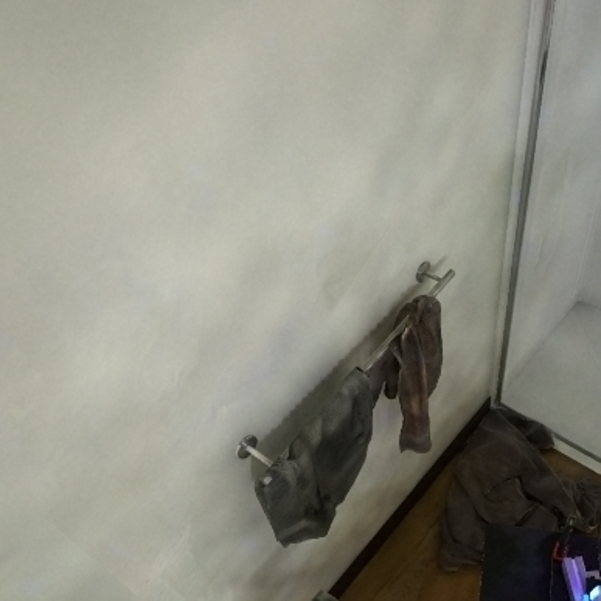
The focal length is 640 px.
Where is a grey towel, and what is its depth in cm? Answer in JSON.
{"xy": [343, 427], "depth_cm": 138.8}
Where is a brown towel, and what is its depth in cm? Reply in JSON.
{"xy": [415, 356], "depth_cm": 144.0}
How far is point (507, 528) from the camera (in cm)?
154.6
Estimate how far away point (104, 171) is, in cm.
76.5
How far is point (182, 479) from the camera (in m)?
1.184
